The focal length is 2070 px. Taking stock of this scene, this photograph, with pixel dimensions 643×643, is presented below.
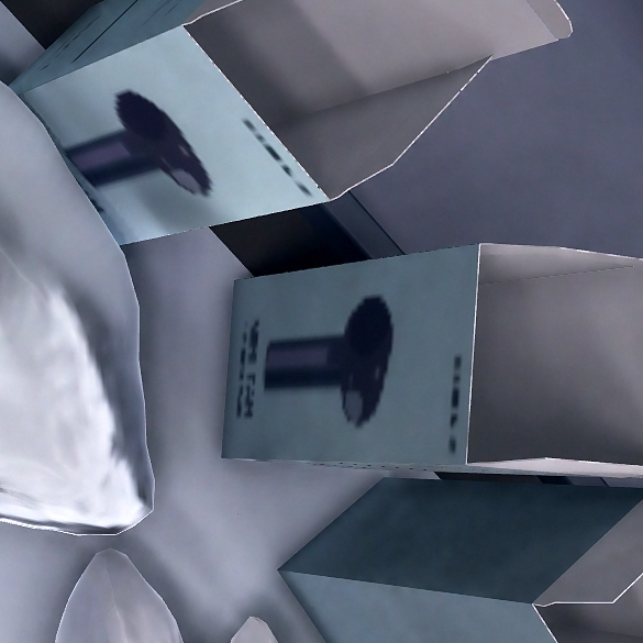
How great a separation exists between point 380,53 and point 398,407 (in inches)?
4.53

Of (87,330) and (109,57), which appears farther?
(87,330)

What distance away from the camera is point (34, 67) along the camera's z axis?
752 millimetres

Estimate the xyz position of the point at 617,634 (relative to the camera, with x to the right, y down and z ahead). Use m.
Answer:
(0.108, 0.114, 0.753)

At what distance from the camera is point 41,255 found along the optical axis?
701 millimetres

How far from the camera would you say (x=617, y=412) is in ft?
2.199

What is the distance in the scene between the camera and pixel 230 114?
2.037 ft

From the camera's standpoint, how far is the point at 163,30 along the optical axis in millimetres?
614

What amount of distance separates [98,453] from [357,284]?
0.107 m

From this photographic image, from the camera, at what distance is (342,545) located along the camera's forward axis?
786 mm

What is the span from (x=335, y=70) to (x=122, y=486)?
0.164 metres

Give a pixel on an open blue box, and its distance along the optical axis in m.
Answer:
[320, 380], 0.728 m

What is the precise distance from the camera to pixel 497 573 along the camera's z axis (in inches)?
26.82

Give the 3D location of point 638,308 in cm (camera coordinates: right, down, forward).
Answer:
(10.2, -0.4, 66.6)

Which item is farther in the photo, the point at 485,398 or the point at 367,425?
the point at 485,398

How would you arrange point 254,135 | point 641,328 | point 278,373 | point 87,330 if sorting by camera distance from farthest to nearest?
point 278,373 → point 87,330 → point 641,328 → point 254,135

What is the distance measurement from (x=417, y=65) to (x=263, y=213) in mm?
68

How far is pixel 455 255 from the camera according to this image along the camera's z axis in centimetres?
65.5
